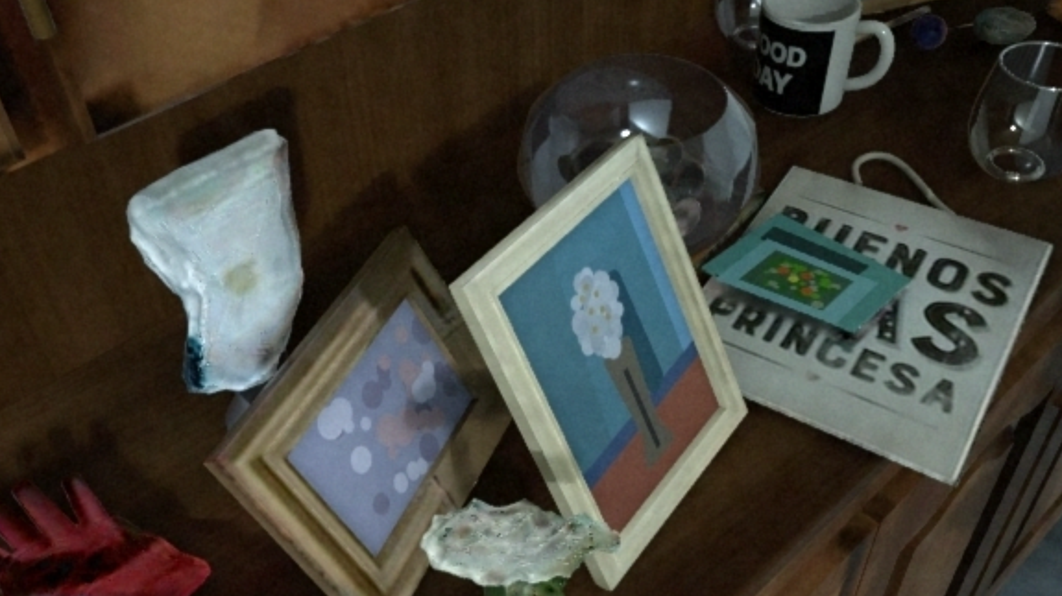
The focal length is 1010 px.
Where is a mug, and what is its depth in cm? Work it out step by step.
Position in the image: (820, 58)
Endpoints: (756, 42), (891, 58)
Size in pixels = sqrt((891 - 756)^2 + (58 - 42)^2) = 136 px
Real size ≈ 10.9 cm
Depth = focal length * real size / size in pixels = 1010 * 10.9 / 136 = 80.9 cm
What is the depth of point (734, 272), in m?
0.700
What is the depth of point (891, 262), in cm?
71.5
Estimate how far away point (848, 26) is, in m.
0.817
